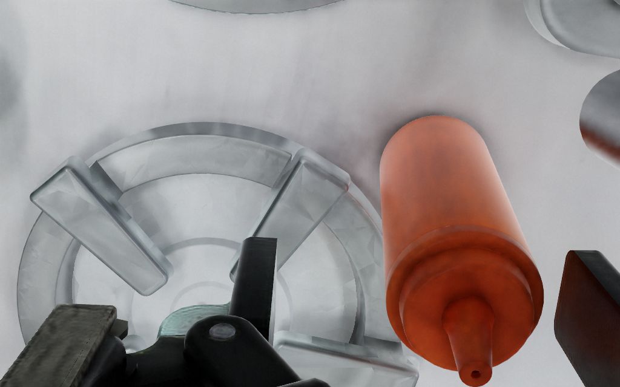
How distant is pixel (155, 19) from the ketchup bottle at (422, 162)?
1: 0.184 m
2: 0.094 m
Answer:
2
Is the ketchup bottle at (422, 162) less than 0.1 m away from where the picture was taken?
1: No
2: Yes
Answer:
1
Who's farther from the camera here, pixel (275, 351) or pixel (155, 19)?
1: pixel (155, 19)
2: pixel (275, 351)
Answer:
1
Is pixel (611, 123) or pixel (515, 36) the nearer one?
1: pixel (515, 36)
2: pixel (611, 123)
Answer:
2
How far into the scene is pixel (102, 29), counting from the camera?
1: 0.231 m
2: 0.335 m
3: 0.486 m
Answer:
1
